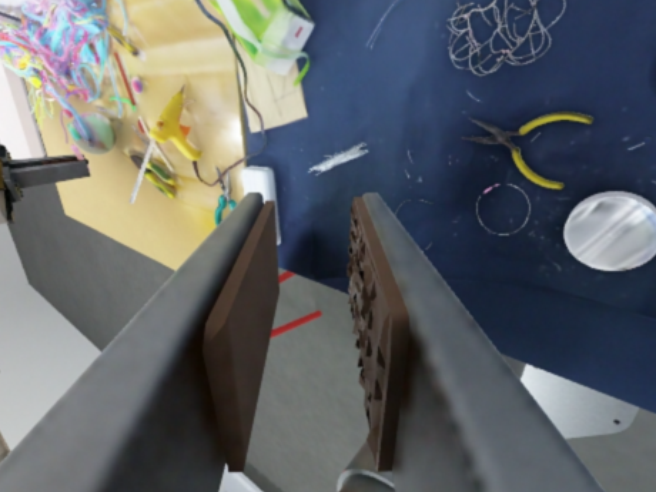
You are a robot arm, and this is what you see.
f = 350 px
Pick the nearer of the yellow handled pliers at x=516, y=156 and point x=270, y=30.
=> The yellow handled pliers at x=516, y=156
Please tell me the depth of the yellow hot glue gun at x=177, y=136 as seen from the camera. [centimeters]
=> ~72.7cm
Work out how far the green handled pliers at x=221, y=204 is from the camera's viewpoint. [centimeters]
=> ~76.5cm
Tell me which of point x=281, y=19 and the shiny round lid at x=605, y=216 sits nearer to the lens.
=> The shiny round lid at x=605, y=216
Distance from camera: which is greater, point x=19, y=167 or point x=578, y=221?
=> Point x=19, y=167
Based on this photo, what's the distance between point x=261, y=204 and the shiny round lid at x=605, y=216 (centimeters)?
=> ~39.6cm
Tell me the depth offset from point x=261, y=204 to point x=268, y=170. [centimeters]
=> ~56.4cm
